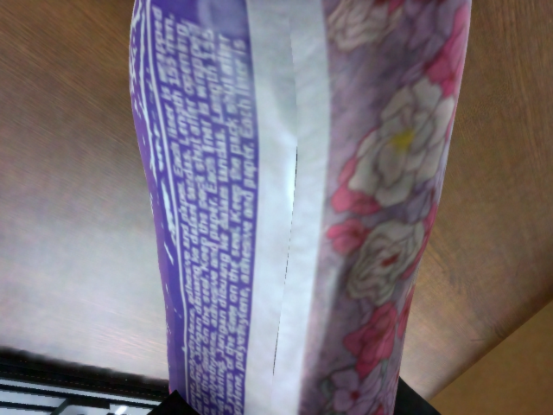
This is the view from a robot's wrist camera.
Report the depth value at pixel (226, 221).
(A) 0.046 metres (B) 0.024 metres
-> A
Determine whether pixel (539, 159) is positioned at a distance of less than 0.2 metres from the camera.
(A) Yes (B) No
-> B
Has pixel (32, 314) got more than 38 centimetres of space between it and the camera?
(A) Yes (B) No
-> B
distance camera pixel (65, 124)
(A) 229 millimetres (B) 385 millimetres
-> A
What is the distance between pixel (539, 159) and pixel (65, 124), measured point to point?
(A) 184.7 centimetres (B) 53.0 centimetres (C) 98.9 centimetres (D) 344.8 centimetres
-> B
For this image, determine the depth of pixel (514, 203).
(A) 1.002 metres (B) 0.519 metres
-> B
